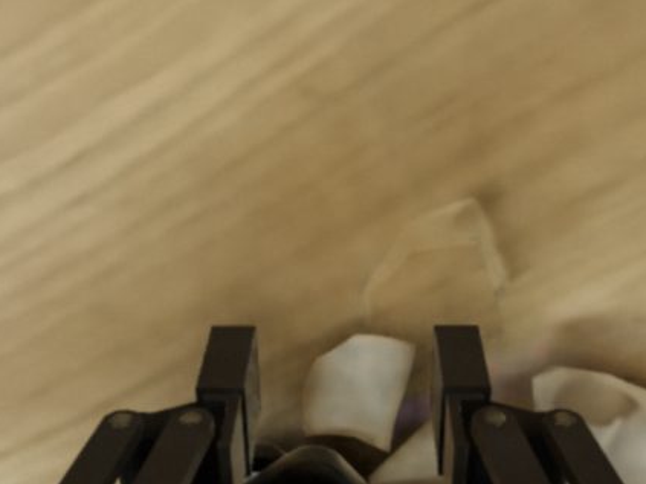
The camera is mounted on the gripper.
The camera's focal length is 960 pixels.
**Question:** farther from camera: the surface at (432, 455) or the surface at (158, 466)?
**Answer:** surface at (432, 455)

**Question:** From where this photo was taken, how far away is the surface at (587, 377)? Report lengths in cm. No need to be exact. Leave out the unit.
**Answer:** 18

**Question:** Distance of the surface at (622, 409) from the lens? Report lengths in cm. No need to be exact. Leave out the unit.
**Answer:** 18

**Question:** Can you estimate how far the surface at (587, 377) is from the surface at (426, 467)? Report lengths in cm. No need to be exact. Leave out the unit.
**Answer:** 4

